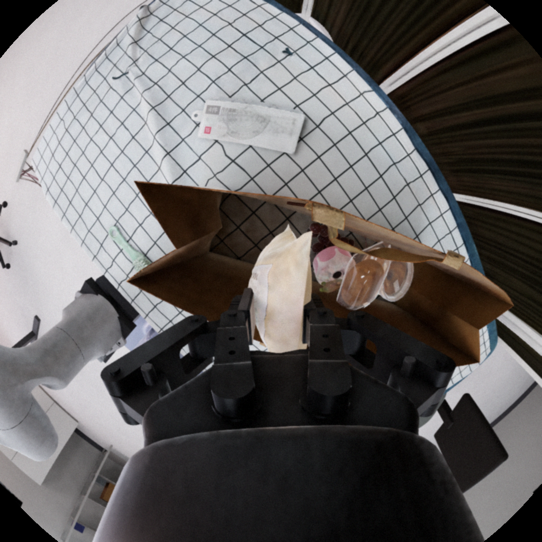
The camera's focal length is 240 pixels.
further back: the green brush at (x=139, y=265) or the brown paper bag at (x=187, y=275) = The green brush.
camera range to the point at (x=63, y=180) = 15.2 in.
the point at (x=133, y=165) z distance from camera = 15.0 in.
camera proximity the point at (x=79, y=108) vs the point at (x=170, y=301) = The point at (x=170, y=301).
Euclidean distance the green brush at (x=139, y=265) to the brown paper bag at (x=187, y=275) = 9.3 in.
